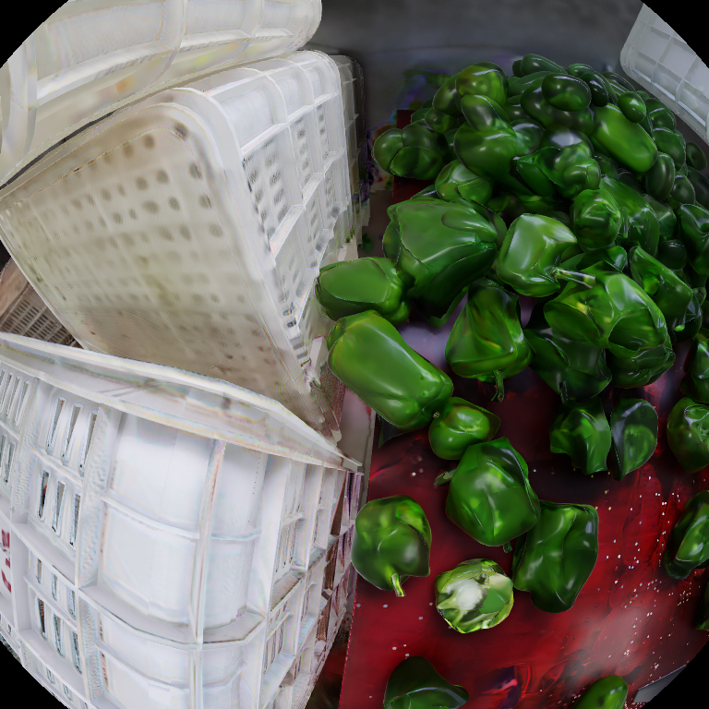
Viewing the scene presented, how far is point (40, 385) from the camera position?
0.101m

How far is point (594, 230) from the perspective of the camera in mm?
207

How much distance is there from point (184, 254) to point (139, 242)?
40mm

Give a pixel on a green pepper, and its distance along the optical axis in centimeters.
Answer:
[352, 356], 26.7 centimeters

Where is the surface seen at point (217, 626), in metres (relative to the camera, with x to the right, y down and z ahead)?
(-0.053, 0.106, 0.081)

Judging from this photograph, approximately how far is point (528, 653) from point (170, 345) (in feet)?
1.736

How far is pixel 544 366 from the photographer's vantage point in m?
0.289

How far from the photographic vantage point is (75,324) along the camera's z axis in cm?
29.9

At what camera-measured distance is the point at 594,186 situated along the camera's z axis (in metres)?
0.256

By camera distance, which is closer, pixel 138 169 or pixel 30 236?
pixel 138 169

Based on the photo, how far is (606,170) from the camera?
267mm

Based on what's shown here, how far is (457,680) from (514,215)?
22.92 inches

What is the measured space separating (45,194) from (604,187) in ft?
1.961

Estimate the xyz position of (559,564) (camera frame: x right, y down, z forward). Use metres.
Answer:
(0.189, 0.193, 0.199)

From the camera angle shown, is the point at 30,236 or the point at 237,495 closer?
the point at 237,495

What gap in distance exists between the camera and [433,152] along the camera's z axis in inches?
15.21

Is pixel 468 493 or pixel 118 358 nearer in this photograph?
pixel 118 358

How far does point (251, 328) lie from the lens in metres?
0.260
